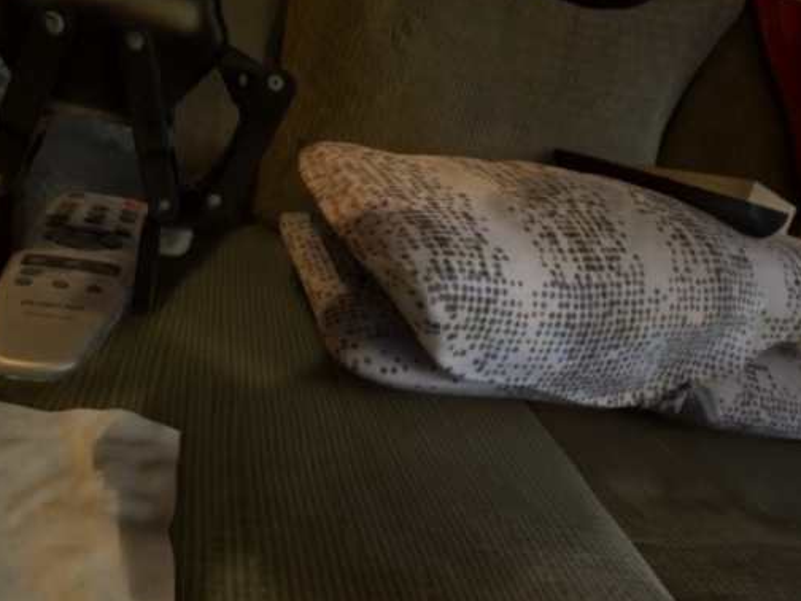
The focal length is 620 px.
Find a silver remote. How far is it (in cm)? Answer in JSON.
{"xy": [42, 337], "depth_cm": 18.3}
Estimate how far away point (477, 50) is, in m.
0.66
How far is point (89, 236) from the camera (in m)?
0.25
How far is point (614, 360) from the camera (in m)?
0.46
